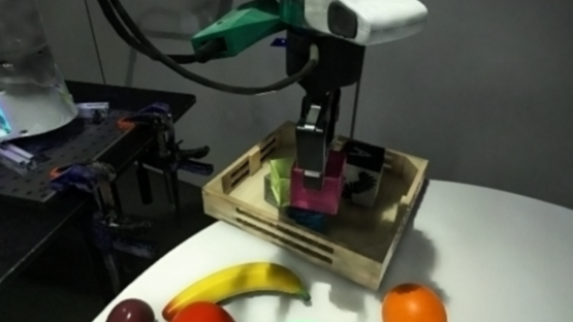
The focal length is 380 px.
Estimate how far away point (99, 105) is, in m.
0.791
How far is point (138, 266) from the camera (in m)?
1.449
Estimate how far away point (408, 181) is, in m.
0.703
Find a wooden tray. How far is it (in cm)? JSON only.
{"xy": [362, 243], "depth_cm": 57.6}
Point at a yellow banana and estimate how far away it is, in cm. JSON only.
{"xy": [234, 282], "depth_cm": 48.1}
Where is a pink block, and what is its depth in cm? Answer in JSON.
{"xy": [335, 160], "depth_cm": 42.9}
